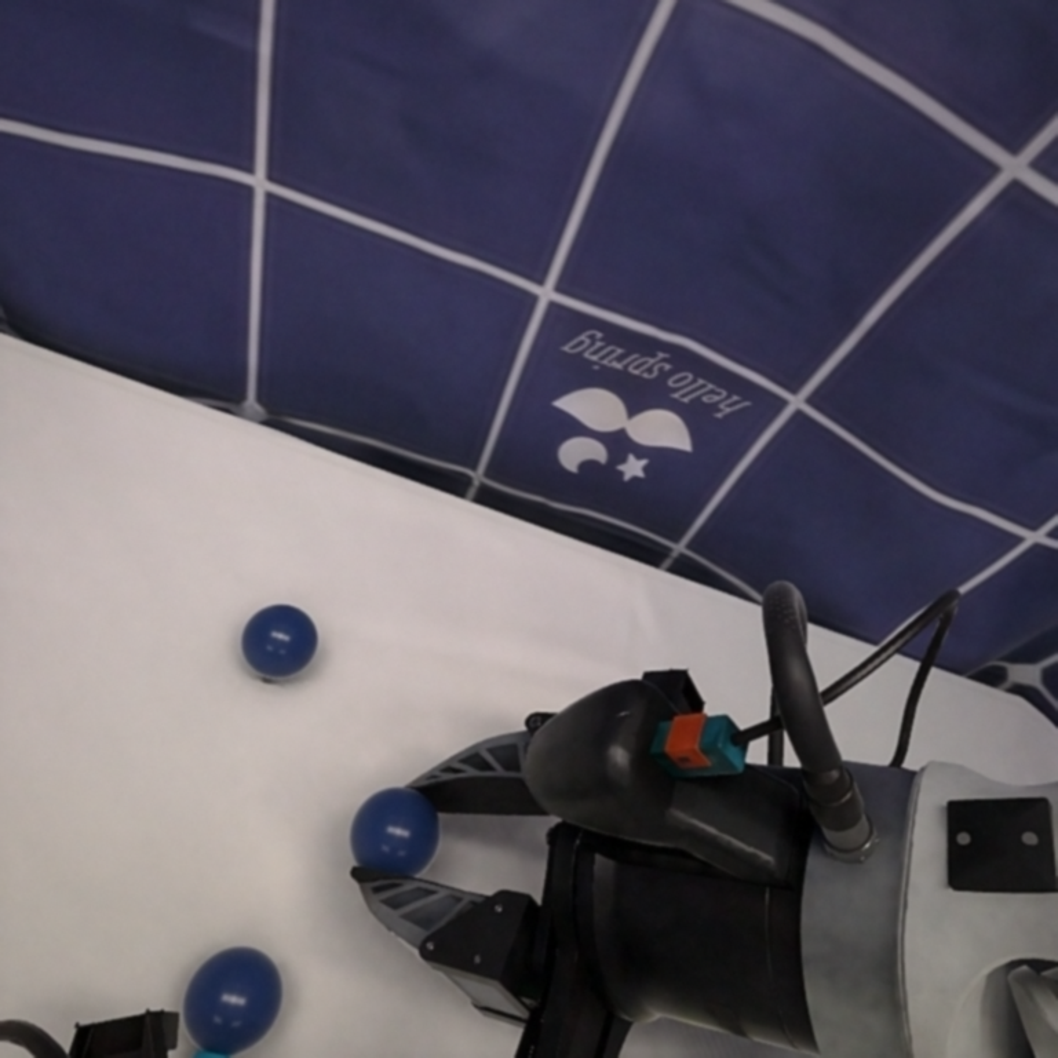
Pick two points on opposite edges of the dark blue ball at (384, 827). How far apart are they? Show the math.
Real size: about 3.3 cm
Endpoints: (352, 821), (440, 838)
Apparent size = sqrt((440 - 352)^2 + (838 - 821)^2) = 90 px
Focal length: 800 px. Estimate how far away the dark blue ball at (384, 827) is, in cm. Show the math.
Distance = focal length * real size / apparent size = 800 * 3.3 / 90 = 29.3 cm
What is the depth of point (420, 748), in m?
0.390
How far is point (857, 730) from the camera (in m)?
0.491
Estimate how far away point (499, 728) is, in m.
0.410
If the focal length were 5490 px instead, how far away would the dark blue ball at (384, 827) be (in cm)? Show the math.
Distance = focal length * real size / apparent size = 5490 * 3.3 / 90 = 201.3 cm
